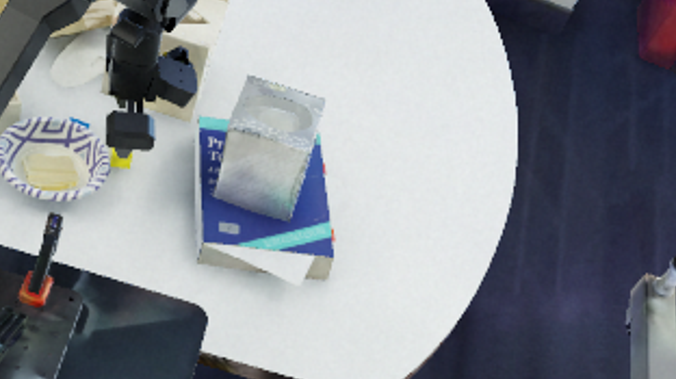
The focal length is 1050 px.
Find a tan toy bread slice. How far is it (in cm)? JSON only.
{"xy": [46, 174], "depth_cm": 141.2}
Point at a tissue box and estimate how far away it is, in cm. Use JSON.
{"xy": [263, 183], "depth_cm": 138.6}
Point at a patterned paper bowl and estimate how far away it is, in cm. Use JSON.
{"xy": [74, 146], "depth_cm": 145.2}
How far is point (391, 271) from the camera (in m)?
1.490
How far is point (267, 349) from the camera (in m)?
1.353
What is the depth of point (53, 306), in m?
1.110
